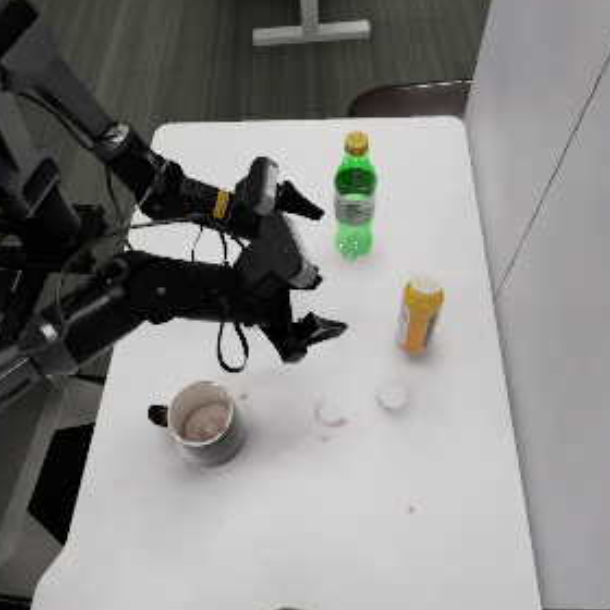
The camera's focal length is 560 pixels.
1. How wide do my fingers need to spread to hold the black mug?
a) 7.8 cm
b) 3.7 cm
c) 5.3 cm
d) 11.3 cm
d) 11.3 cm
2. Please determine how far apart the green soda bottle at x=360, y=201 and the orange juice bottle at x=412, y=336 are.
a) 28.5 cm
b) 19.7 cm
c) 41.2 cm
d) 13.6 cm
b) 19.7 cm
3. Where along the depth axis is the black mug, counting from the camera?
a) 42.2 cm
b) 67.5 cm
c) 26.3 cm
d) 108.0 cm
b) 67.5 cm
4. Estimate how far from the lens the orange juice bottle at x=412, y=336 is.
a) 130.6 cm
b) 75.3 cm
c) 392.9 cm
d) 226.5 cm
b) 75.3 cm
